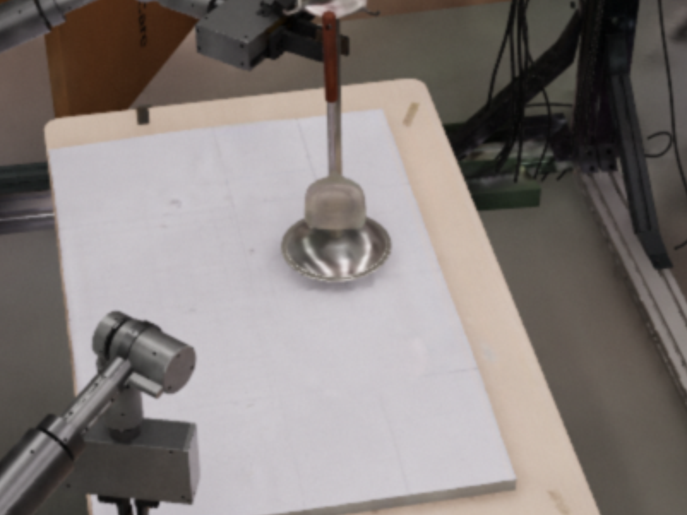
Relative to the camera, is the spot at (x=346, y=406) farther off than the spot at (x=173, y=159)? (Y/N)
N
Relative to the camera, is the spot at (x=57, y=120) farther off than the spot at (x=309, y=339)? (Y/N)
Y
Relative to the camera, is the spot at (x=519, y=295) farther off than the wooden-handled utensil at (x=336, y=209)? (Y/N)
Y
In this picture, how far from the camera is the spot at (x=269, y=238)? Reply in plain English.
The spot at (x=269, y=238) appears at a camera distance of 2.58 m.
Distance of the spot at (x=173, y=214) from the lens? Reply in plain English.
The z-distance from the camera to the spot at (x=173, y=214) is 2.62 m.
